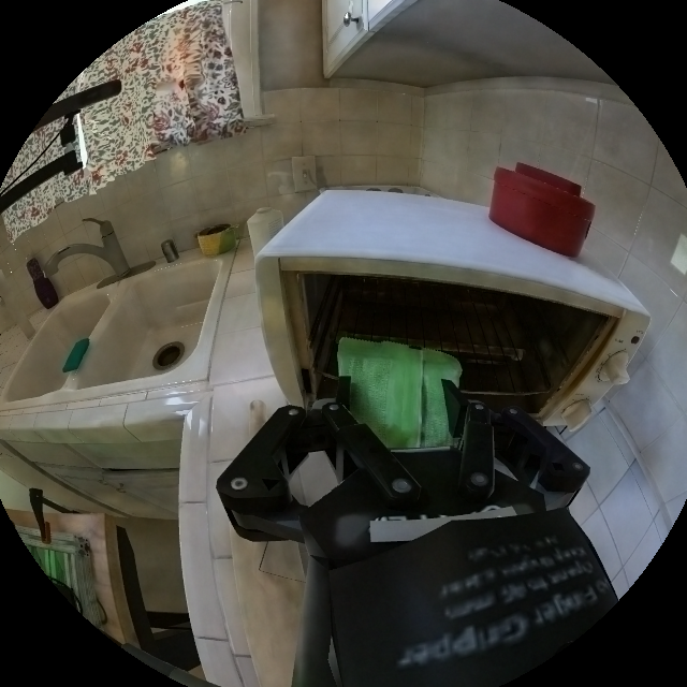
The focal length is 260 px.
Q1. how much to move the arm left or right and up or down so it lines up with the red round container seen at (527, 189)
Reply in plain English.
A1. Needs 12.9 cm right and 16.2 cm up to point at the red round container seen at (527, 189).

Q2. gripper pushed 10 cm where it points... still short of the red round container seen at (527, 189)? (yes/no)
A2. No.

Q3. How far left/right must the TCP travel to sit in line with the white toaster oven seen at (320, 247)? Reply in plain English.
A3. My estimate is 4.9 cm left.

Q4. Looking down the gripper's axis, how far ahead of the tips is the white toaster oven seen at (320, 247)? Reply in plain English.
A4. About 1.3 cm, forward only.

